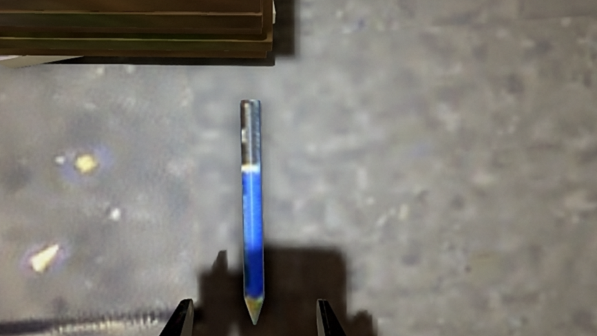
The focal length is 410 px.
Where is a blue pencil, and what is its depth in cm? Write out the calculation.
Location: (251, 212)
Edges: (249, 99), (254, 325)
Apparent size = √((254 − 249)² + (325 − 99)²) = 226 px
Actual size ≈ 9.1 cm
Distance from the camera = focal length × actual size / apparent size = 410 × 9.1 / 226 = 16.5 cm
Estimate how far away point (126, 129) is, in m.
0.172
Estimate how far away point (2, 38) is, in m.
0.136
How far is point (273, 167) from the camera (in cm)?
17.3
